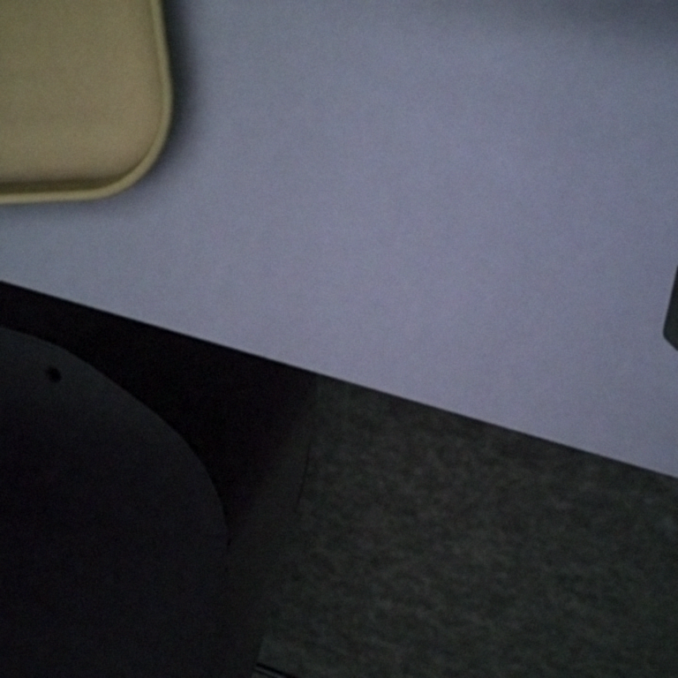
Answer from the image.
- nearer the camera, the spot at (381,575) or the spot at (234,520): The spot at (234,520)
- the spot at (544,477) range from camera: 90.6 cm
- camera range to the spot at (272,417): 63.3 cm
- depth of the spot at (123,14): 22.8 cm
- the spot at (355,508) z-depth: 97.7 cm
